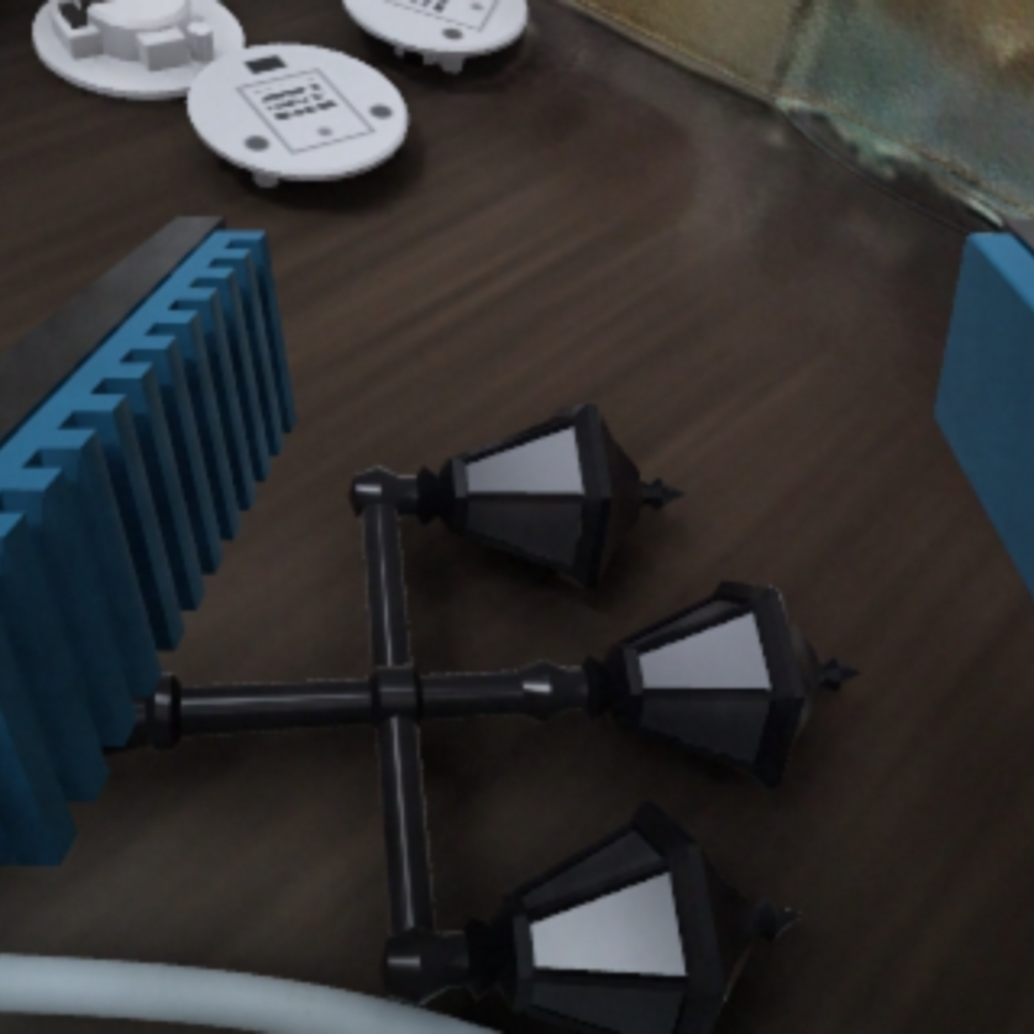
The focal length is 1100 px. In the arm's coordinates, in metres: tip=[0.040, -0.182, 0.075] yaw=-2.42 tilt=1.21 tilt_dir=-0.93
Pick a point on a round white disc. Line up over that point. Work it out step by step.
Round white disc: pixel (321, 98)
Where the gripper would land: (511, 671)
Gap right in the image ≈ -0.042 m
Gap up in the image ≈ 0.117 m
Image right, in the arm's axes = (cos(yaw), sin(yaw)) = (cos(-2.42), sin(-2.42)) = (-0.751, -0.661)
Image up, in the arm's axes = (-sin(yaw), cos(yaw)) = (0.661, -0.751)
Move = gap right × image right + gap up × image up = -0.042 × (-0.751, -0.661) + 0.117 × (0.661, -0.751) = (0.109, -0.060) m
Goal = tip + move = (0.040, -0.182) + (0.109, -0.060) = (0.149, -0.242) m
Length of the move = √(0.109² + (-0.060)²) = 0.124 m
Lined up to begin with (within 0.02 m)? 0.124 ≥ 0.02, so no
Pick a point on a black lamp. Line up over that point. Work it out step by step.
Black lamp: pixel (731, 689)
Where the gripper would land: (511, 671)
Gap right in the image ≈ 0.026 m
Gap up in the image ≈ -0.003 m
Image right, in the arm's axes = (cos(yaw), sin(yaw)) = (cos(-2.42), sin(-2.42)) = (-0.751, -0.661)
Image up, in the arm's axes = (-sin(yaw), cos(yaw)) = (0.661, -0.751)
Move = gap right × image right + gap up × image up = 0.026 × (-0.751, -0.661) + (-0.003) × (0.661, -0.751) = (-0.022, -0.015) m
Goal = tip + move = (0.040, -0.182) + (-0.022, -0.015) = (0.018, -0.197) m
Length of the move = √((-0.022)² + (-0.015)²) = 0.027 m
Lined up to begin with (within 0.02 m)? 0.027 ≥ 0.02, so no
